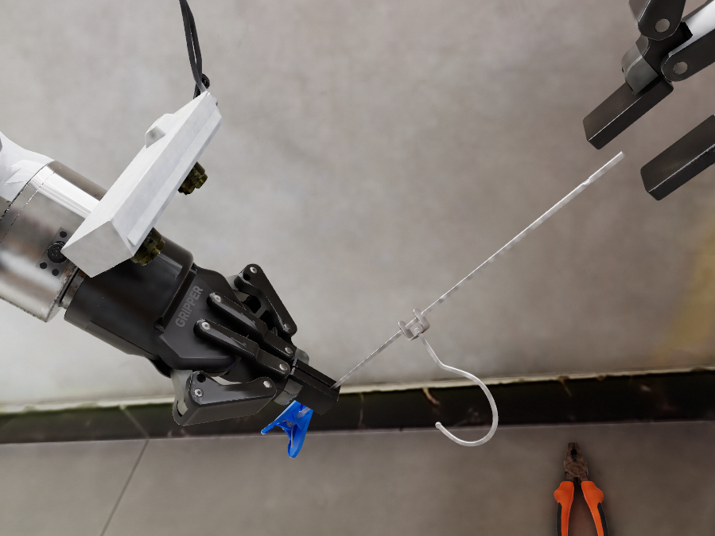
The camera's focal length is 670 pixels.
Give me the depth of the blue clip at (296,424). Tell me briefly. The distance between the lens and the blue clip at (296,424) is 48.5 cm.
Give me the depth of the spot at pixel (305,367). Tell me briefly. The distance between the lens and the spot at pixel (305,367) is 44.3 cm.
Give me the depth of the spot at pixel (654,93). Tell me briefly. The distance between the lens and the spot at pixel (654,93) is 27.2 cm.
